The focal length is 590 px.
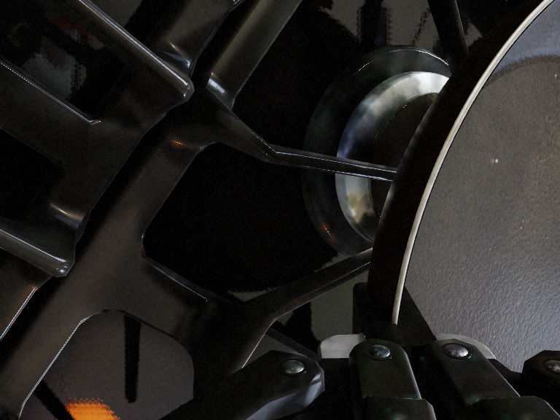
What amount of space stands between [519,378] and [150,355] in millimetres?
171

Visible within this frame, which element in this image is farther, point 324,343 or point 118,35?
point 118,35

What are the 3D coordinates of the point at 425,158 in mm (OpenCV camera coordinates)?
(34, -12, 138)

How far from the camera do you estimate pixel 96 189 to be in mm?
195

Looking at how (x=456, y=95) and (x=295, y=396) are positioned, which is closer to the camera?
(x=295, y=396)

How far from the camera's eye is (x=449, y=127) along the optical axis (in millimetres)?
135

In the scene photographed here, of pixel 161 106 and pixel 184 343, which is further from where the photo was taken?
pixel 184 343

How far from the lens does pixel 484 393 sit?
0.344 ft

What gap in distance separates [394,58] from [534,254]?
0.355ft

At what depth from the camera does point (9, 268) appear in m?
0.187

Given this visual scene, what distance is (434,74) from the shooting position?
0.268 m

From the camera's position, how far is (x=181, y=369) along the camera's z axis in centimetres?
26.2

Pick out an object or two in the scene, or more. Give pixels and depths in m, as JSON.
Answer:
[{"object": "grate", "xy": [95, 155], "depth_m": 0.192}]

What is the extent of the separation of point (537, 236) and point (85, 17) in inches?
6.86

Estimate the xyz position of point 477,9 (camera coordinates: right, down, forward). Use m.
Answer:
(0.099, -0.101, 0.295)

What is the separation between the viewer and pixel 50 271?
0.554 ft

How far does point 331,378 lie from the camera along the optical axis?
12.0 cm

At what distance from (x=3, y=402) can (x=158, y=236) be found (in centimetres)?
8.2
